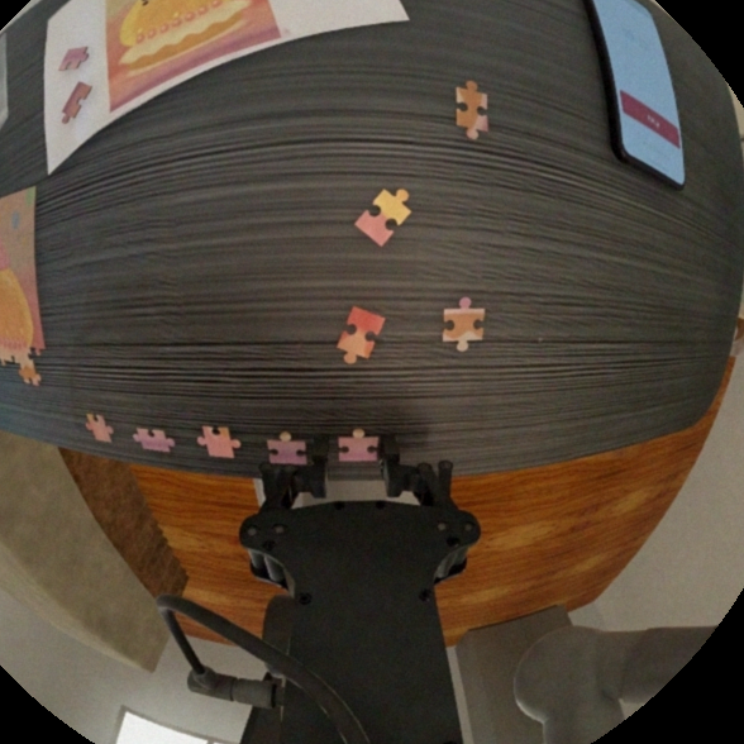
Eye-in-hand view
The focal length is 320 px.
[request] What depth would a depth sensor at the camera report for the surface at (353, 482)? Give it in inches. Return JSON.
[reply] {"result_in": 21.8}
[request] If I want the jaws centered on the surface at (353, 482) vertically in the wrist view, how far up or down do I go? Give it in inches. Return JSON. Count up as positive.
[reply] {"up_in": -12.0}
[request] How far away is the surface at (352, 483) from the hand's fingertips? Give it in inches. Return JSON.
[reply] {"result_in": 16.8}
